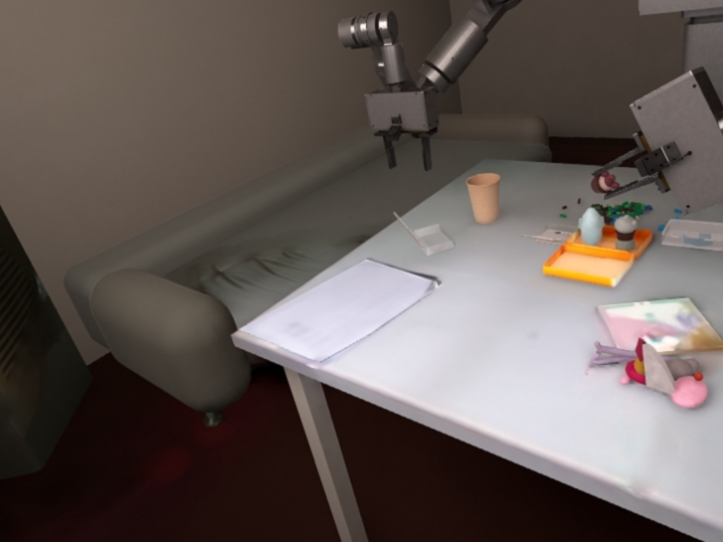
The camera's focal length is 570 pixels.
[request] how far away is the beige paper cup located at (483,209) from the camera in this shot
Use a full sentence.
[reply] The camera is 1.24m from the beige paper cup located at (483,209).
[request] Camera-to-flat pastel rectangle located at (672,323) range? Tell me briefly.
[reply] It's about 0.82m away.
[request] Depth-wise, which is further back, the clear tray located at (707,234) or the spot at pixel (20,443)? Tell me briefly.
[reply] Probably the spot at pixel (20,443).
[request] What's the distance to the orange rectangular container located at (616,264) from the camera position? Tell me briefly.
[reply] That's 1.00m.
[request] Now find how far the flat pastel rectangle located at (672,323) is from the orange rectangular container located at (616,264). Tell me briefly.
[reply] Roughly 0.20m in a straight line.
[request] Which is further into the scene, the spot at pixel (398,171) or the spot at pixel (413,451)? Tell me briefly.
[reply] Probably the spot at pixel (398,171).
